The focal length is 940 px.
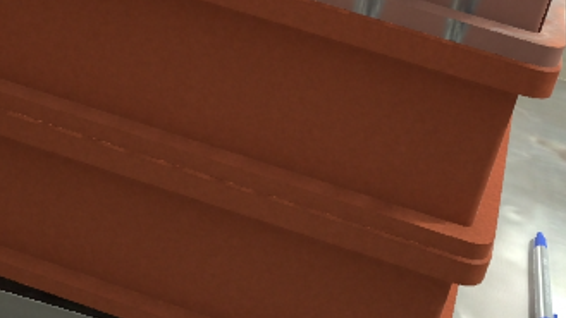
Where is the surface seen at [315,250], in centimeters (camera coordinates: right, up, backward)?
(2.0, -5.6, -57.5)

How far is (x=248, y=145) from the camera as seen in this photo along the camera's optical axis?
55.9 centimetres

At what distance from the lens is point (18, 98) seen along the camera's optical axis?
22.52 inches

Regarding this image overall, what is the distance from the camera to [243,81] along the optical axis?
543 millimetres

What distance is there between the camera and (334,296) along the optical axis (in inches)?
23.02

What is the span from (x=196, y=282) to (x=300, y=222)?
9.7 cm

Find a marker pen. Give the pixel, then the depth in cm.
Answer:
(539,258), 79.4 cm

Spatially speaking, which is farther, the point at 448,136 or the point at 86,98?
the point at 86,98

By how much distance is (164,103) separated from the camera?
22.15 inches

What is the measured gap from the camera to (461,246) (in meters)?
0.532

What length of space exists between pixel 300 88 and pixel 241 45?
41 mm

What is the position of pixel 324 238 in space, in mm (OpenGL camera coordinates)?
(24, -46, -551)

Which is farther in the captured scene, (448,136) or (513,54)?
(448,136)

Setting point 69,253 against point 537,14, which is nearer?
point 537,14

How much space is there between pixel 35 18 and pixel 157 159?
0.110 metres

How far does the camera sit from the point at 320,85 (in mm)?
531

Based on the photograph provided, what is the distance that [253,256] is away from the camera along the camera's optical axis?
0.589 meters

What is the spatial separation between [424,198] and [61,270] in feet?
0.820
